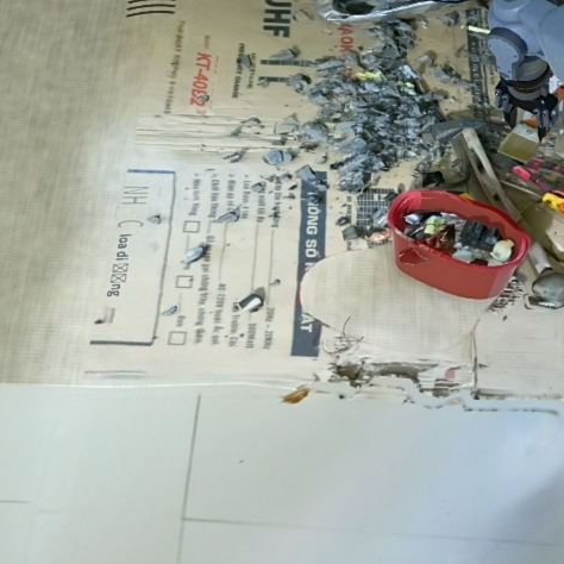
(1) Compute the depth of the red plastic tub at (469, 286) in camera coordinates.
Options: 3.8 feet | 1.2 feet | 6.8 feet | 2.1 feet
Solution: 6.8 feet
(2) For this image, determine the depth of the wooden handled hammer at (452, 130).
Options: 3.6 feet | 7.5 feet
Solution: 7.5 feet
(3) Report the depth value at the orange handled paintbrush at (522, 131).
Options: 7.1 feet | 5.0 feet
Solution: 7.1 feet
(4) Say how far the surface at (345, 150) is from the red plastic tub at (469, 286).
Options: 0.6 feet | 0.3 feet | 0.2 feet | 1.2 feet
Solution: 1.2 feet
